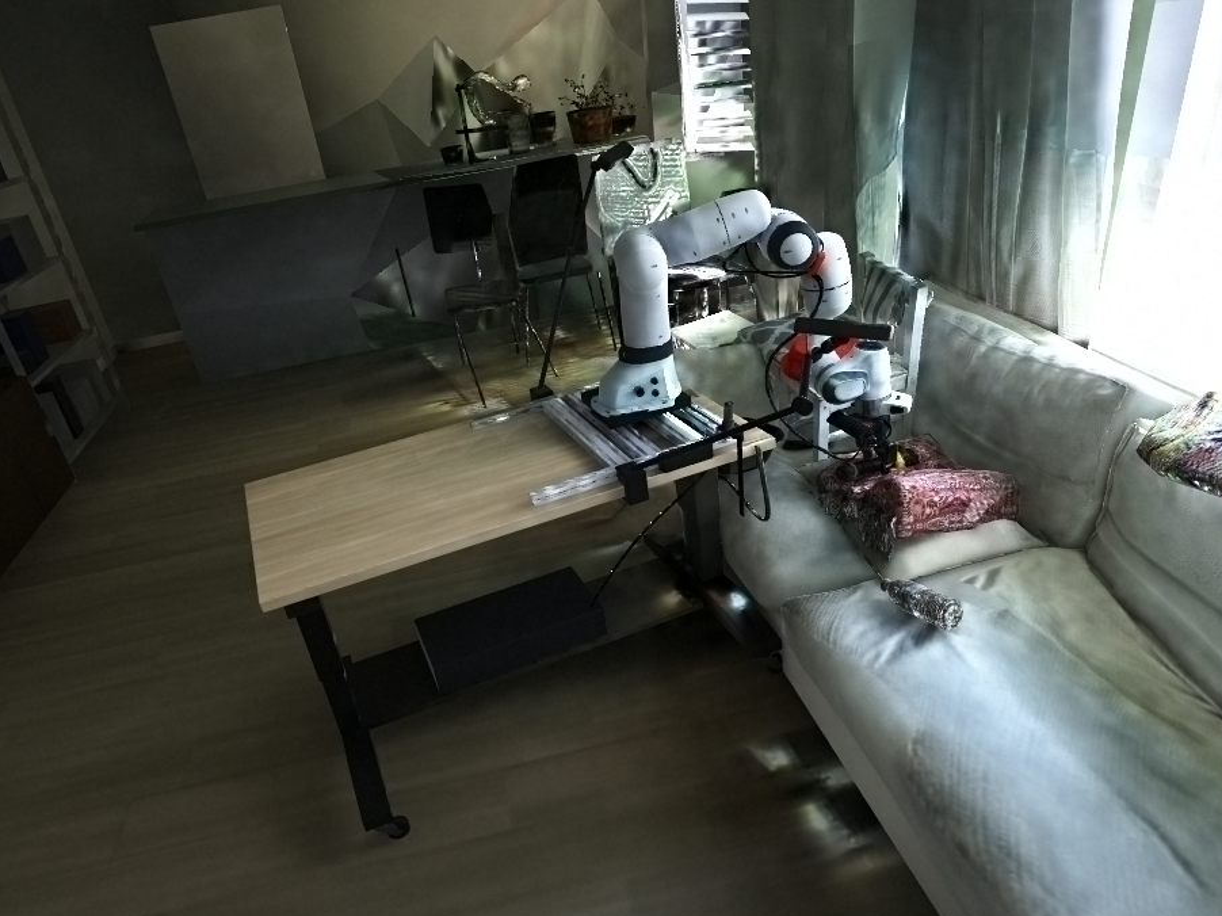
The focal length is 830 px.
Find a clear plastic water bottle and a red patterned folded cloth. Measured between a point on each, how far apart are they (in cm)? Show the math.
Clear plastic water bottle: pixel (916, 600), depth ≈ 173.4 cm
Red patterned folded cloth: pixel (944, 496), depth ≈ 190.4 cm
Offset across the image ≈ 26.1 cm
Depth offset = 190.4 - 173.4 = 17.0 cm
Total distance = √(offset across the image² + depth offset²) = √(26.1² + 17.0²) = 31.1 cm
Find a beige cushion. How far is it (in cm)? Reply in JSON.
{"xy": [917, 561], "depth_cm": 190.5}
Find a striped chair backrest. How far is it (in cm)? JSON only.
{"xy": [879, 287], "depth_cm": 221.6}
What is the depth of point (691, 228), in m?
1.81
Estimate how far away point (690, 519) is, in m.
2.26
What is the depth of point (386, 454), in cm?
210.5
